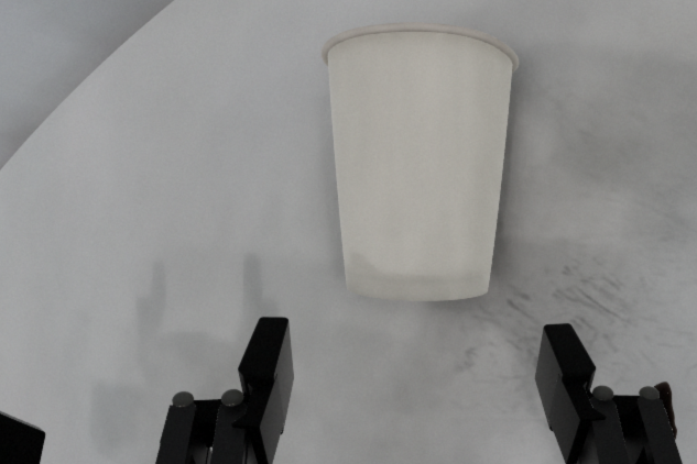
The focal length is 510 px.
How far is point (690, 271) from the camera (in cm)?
16.5
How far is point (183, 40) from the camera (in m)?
0.278
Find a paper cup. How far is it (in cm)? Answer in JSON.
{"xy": [411, 200], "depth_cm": 14.9}
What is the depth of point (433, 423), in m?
0.196
